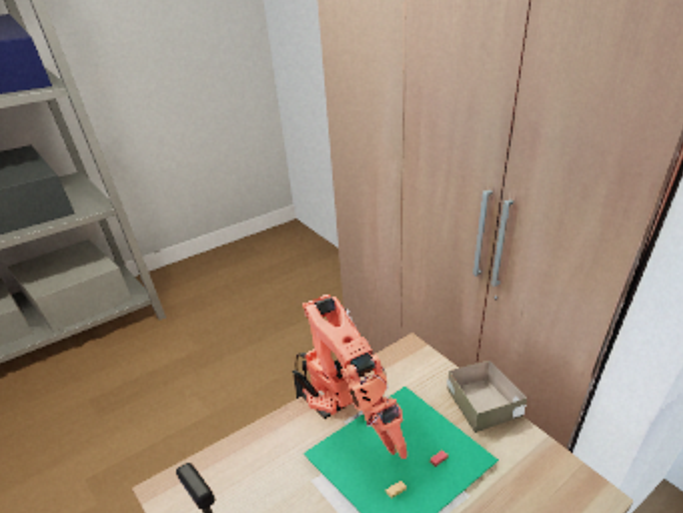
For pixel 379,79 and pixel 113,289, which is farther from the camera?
Pixel 113,289 sits farther back.
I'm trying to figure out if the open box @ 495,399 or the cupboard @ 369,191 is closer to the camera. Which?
The open box, I think.
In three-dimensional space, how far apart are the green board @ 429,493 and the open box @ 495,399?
Around 27.0 cm.
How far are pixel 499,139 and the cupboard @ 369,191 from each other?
Just about 50.5 cm.
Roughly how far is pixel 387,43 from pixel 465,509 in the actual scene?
My estimate is 98.6 cm.
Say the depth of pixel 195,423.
About 198.6 cm from the camera.
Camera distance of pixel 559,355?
110.5 cm from the camera.
